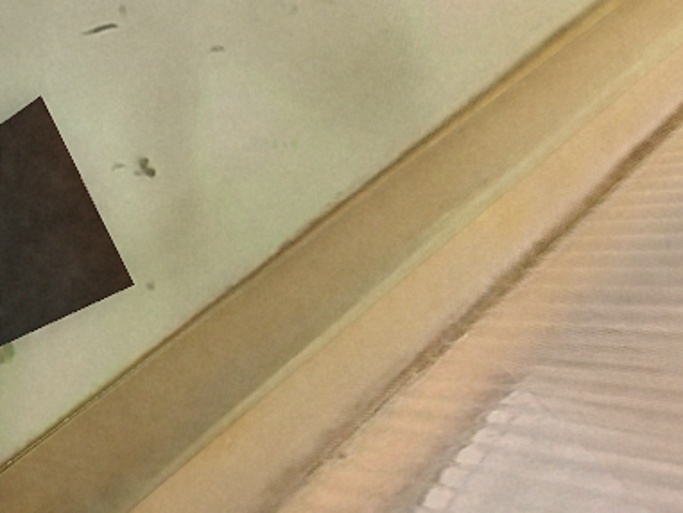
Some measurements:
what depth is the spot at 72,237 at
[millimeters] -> 240 millimeters
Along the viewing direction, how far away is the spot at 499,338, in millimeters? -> 236 millimeters
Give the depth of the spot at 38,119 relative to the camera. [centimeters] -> 23.5 centimeters
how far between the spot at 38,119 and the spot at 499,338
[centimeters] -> 11.1 centimeters
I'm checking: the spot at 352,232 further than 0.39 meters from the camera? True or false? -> false
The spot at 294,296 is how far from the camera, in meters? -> 0.253 meters
